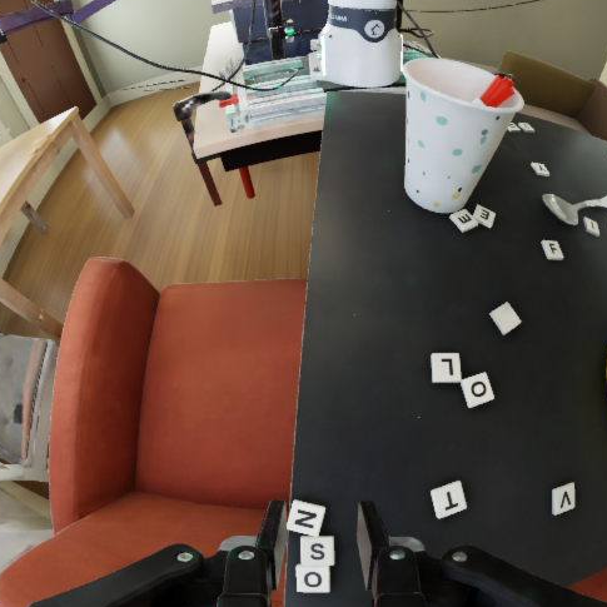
1. what depth is the paper cup at x=446, y=152 at
Reply in plain English.
The camera is 17.9 cm from the paper cup at x=446, y=152.
2. Which is farther from the spot the photo was taken from, the spot at pixel x=512, y=103 or the silver spoon at x=567, y=215? Reply in plain English.
The silver spoon at x=567, y=215.
3. Find the real distance, not the image one, between the paper cup at x=446, y=152 and the spot at pixel x=512, y=103. Reply in plain English.
It's about 7.1 cm.
